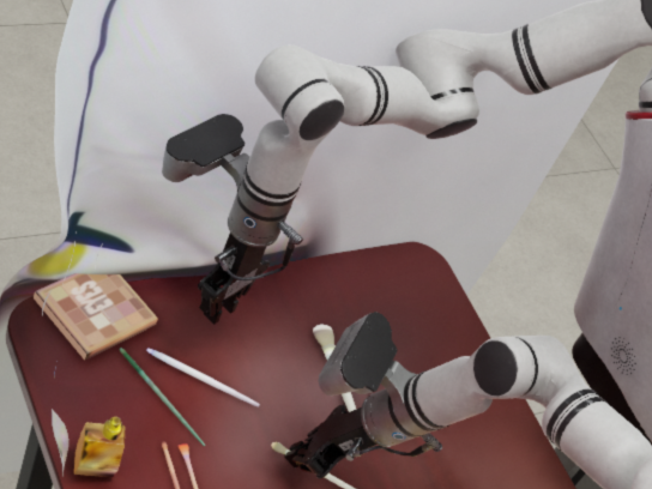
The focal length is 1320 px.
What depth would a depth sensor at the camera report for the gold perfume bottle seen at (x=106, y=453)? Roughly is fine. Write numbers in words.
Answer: four feet
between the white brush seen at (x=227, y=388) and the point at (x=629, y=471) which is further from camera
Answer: the white brush seen at (x=227, y=388)
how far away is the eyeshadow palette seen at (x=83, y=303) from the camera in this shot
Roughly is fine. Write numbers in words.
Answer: five feet
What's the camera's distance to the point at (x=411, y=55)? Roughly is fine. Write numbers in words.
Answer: five feet
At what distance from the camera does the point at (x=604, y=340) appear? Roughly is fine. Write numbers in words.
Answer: four feet
